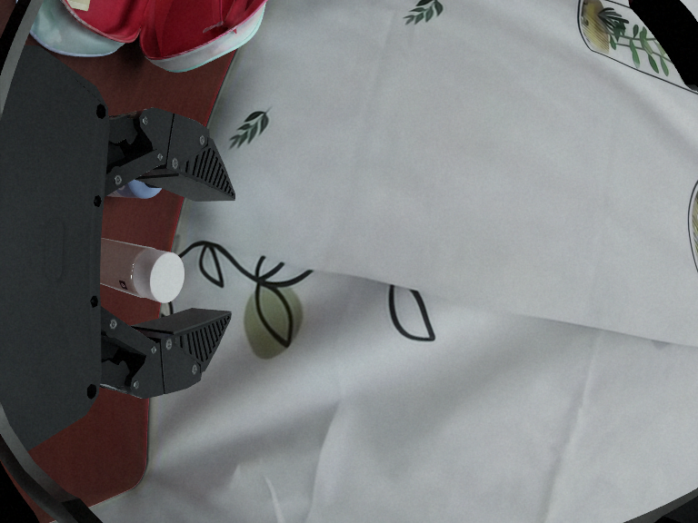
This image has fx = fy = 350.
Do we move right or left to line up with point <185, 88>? Easy: left.
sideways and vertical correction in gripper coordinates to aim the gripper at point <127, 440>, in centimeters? It's 18.6 cm to the left and 21.6 cm down.
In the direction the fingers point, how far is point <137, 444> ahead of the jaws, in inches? 4.7 in forward.
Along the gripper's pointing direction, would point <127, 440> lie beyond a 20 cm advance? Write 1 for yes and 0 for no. 0
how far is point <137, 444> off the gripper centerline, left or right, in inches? About 7.3 in to the left, I think.
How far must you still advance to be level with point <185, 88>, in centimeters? Roughly 13.6 cm.
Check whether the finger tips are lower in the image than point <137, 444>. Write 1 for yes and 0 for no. 0.
